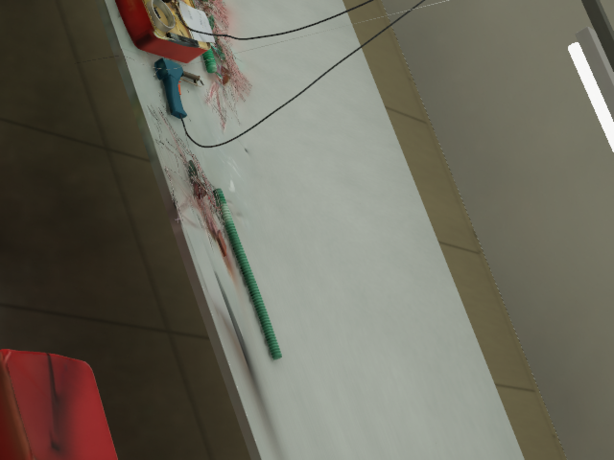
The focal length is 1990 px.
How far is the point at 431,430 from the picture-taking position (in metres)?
4.917

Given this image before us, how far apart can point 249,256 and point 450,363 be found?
2.819 feet

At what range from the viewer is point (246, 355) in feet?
14.231

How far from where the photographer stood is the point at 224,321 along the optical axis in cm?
432.9

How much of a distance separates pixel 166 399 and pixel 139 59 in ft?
4.002

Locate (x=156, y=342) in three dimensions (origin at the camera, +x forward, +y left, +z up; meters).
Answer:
(5.559, 0.419, -0.315)

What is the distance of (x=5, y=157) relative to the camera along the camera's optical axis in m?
5.375

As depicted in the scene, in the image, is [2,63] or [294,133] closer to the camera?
[294,133]

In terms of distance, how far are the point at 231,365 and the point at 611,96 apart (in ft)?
3.231

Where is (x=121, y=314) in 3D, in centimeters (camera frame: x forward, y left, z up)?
(547.6, 51.0, -23.3)

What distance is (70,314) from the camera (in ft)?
17.289

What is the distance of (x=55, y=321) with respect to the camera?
5196 mm

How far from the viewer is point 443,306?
5.348m

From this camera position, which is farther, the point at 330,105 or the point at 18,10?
the point at 18,10

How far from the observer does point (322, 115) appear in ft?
17.375

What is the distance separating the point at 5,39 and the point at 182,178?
1.385m

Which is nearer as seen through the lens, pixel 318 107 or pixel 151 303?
pixel 318 107
